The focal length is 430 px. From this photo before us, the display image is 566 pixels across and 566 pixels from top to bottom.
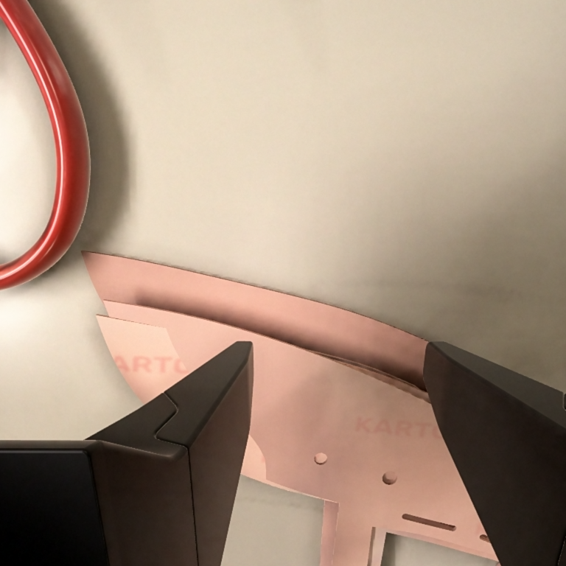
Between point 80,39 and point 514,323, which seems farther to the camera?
point 514,323

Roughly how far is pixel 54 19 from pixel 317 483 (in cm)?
16.7

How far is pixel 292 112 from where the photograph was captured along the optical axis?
5.17 inches

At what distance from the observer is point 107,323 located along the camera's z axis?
0.441 feet

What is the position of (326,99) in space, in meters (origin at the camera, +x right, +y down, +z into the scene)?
(0.013, -0.055, 0.131)

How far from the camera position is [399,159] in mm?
136

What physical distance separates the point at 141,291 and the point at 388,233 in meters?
0.083

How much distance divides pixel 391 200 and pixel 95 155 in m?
0.093

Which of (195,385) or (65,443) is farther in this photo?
(195,385)

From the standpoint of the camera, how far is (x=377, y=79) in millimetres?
130

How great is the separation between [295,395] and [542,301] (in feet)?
0.299

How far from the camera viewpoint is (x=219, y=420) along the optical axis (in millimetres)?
71

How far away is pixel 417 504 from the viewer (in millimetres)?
155

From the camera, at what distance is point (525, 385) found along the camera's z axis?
0.253 ft

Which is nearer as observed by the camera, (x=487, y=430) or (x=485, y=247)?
(x=487, y=430)

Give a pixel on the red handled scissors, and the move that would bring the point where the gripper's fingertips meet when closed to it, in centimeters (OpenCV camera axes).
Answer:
[23,268], offset (-9.0, -2.4, 1.7)

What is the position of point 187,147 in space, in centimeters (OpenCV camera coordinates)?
(-2.9, -4.2, 13.3)

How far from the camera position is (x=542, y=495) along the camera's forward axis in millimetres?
66
